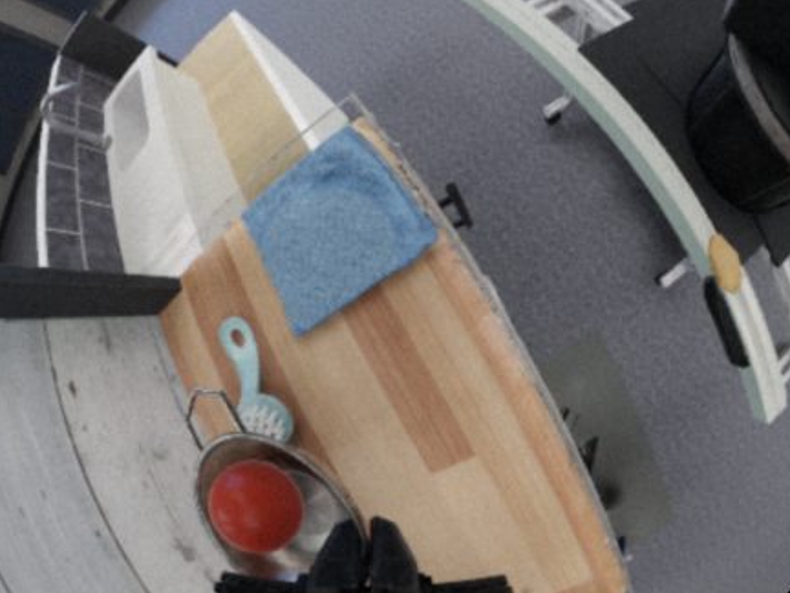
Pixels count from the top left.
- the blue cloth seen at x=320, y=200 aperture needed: 11 cm
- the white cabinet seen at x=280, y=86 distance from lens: 39 cm
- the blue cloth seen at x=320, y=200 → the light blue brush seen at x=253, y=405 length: 14 cm
